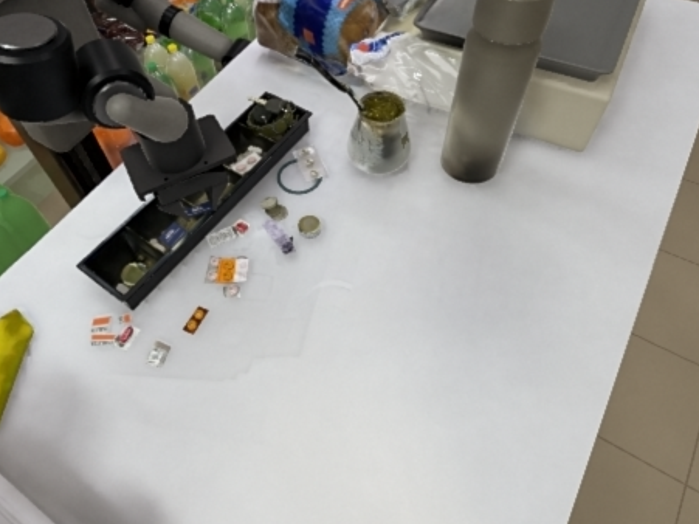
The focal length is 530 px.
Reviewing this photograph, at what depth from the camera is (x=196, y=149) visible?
0.476m

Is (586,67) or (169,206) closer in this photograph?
(169,206)

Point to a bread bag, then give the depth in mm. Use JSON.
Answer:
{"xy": [343, 22], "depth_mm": 704}

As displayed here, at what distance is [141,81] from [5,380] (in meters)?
0.356

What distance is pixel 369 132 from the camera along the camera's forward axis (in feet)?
2.059

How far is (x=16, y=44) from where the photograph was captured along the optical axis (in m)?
0.325

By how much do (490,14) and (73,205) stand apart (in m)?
1.030

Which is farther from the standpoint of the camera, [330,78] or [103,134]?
[103,134]

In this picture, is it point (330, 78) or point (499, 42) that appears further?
point (330, 78)

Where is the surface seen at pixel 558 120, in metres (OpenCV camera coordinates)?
(0.255, -0.179, 0.676)

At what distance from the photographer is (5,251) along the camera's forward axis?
1.572 m

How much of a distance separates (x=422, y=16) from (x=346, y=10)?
0.108m

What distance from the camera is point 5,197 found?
4.990 ft

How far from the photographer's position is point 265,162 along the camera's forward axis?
0.668 metres

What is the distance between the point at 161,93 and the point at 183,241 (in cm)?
19.7

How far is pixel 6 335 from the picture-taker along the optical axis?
552 mm

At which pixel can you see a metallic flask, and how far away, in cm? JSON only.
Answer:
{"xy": [504, 58], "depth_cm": 51.7}

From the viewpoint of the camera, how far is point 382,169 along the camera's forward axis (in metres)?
0.663

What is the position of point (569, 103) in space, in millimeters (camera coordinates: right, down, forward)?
(258, -193, 650)

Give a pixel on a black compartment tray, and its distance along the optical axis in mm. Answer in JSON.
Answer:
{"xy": [117, 255], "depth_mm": 606}
